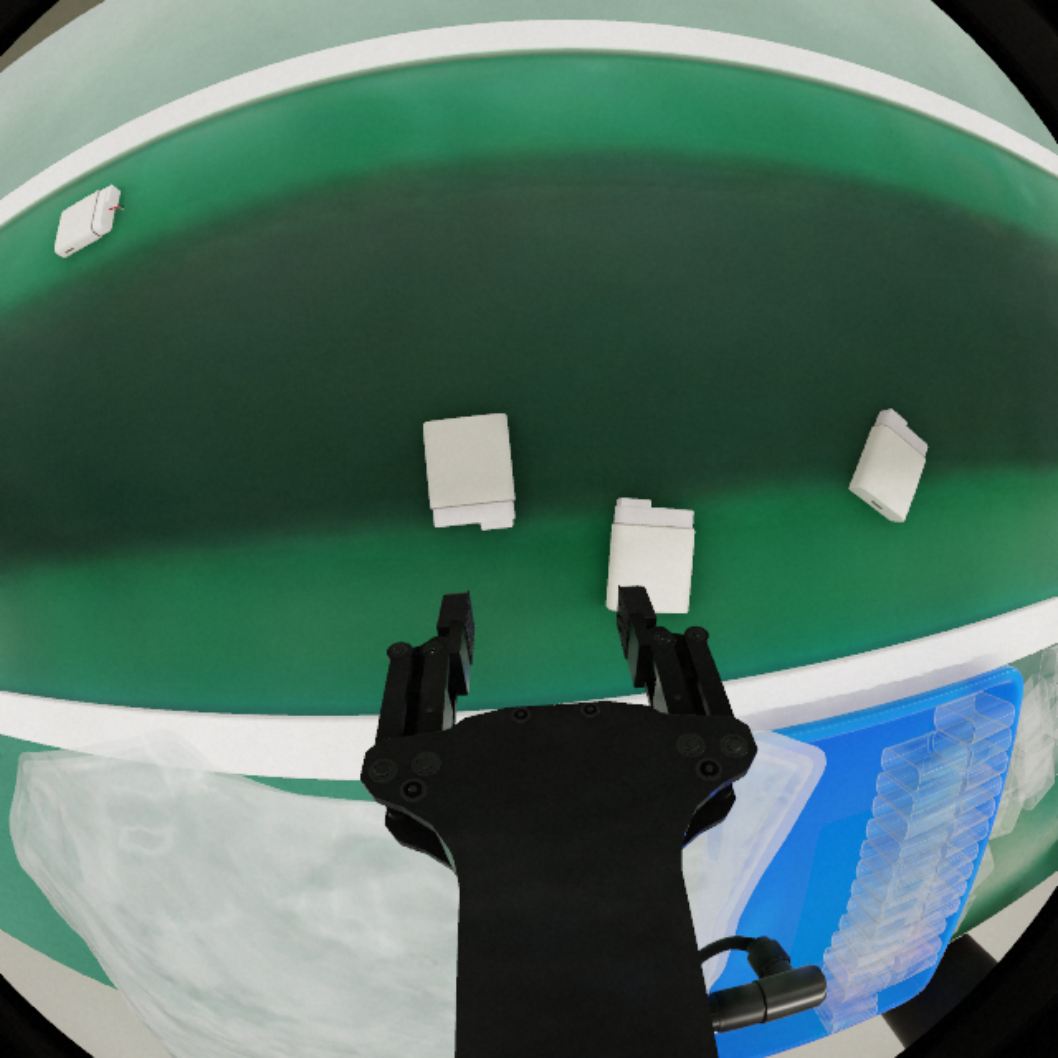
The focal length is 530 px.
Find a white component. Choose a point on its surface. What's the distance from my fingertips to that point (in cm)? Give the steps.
Where the fingertips would meet: at (544, 606), depth ≈ 17.4 cm
White component: at (468, 442), depth ≈ 24.1 cm
Ahead = object depth - fingertip depth = 24.1 - 17.4 = 6.7 cm
Right of the fingertips ≈ -3.3 cm
Down from the fingertips ≈ -6.6 cm
Distance = sqrt(ahead^2 + right^2 + down^2) = sqrt(6.7^2 + (-3.3)^2 + (-6.6)^2) = 10.0 cm
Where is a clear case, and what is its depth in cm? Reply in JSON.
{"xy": [878, 890], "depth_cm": 24.0}
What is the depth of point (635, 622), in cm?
15.3
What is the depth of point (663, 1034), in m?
0.055
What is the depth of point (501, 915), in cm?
7.7
